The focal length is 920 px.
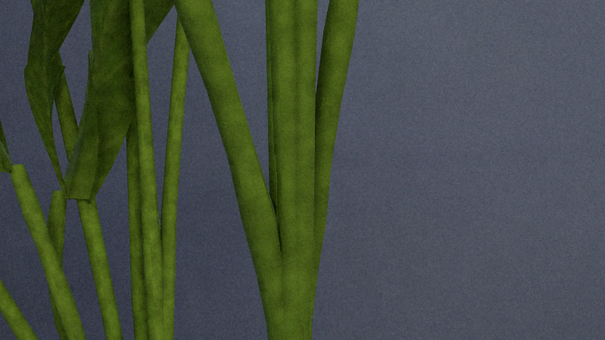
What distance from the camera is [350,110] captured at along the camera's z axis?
0.34 m

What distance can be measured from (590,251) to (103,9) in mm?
238

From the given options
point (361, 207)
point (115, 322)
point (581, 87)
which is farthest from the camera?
point (361, 207)

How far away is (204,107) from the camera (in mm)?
350

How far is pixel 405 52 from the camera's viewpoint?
1.095 feet

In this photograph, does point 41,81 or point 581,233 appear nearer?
point 41,81

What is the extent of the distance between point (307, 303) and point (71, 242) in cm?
30.3

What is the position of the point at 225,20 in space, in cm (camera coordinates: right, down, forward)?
(-2.9, -5.5, 34.2)

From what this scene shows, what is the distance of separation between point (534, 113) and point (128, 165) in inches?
8.31

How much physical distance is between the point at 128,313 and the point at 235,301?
44 millimetres

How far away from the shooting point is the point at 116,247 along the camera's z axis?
14.43 inches

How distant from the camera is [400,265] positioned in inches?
13.77

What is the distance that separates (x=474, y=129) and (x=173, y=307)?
211 millimetres

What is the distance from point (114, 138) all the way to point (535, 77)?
0.696ft

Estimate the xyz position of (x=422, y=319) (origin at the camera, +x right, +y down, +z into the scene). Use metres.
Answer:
(0.046, 0.057, 0.352)

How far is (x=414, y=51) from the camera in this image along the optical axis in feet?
1.09

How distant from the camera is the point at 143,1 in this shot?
158 mm

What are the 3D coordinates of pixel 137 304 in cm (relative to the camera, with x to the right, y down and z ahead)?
(-2.6, 2.1, 14.6)

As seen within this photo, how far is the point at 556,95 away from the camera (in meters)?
0.33

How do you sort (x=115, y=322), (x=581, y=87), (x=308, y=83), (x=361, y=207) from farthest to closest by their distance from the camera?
(x=361, y=207) > (x=581, y=87) > (x=115, y=322) > (x=308, y=83)

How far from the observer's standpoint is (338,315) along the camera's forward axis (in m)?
0.36

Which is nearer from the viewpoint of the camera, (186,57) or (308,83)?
(308,83)

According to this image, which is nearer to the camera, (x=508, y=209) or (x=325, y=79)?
(x=325, y=79)
